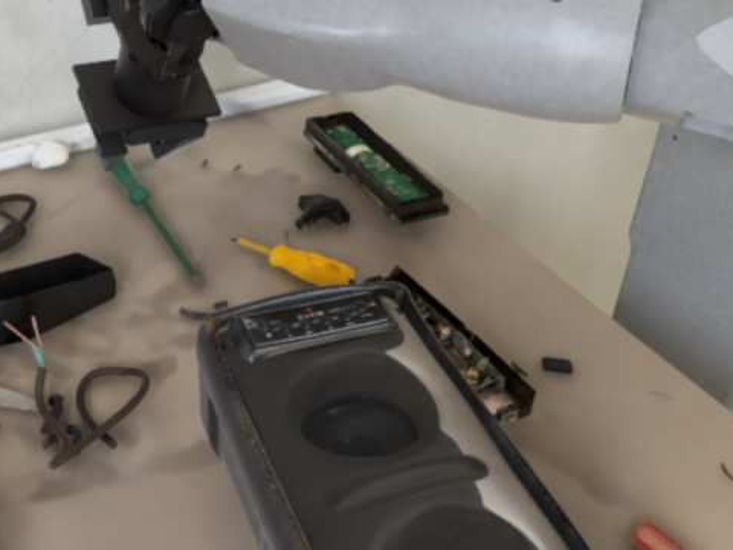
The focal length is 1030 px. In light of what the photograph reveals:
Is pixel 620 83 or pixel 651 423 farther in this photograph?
pixel 651 423

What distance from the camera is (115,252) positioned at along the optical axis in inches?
34.66

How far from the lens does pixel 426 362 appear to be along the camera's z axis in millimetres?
607

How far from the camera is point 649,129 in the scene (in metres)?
1.69

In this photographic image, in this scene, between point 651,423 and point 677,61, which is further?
point 651,423

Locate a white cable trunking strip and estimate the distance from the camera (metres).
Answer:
[19, 153], 0.974 metres

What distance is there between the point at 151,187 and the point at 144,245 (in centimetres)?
9.7

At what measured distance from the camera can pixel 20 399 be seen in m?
0.72

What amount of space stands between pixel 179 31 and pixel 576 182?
3.410ft

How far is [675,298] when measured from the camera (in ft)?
3.37

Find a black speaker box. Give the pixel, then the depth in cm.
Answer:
[321,306], 63.2 cm

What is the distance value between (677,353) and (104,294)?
57.6 centimetres

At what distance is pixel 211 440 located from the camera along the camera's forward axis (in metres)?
0.64

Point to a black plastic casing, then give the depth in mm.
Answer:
[67,289], 782 mm

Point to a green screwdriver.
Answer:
[138, 199]

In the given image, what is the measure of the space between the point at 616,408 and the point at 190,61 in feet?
1.35

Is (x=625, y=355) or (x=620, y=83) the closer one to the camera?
(x=620, y=83)

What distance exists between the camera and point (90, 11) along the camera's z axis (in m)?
0.84

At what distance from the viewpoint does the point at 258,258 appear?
89.4 centimetres

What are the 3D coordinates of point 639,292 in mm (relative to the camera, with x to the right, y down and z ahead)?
(281, 18, 1066)

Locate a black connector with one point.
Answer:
(307, 205)

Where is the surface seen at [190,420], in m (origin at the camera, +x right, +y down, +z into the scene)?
(-0.124, 0.103, 0.726)
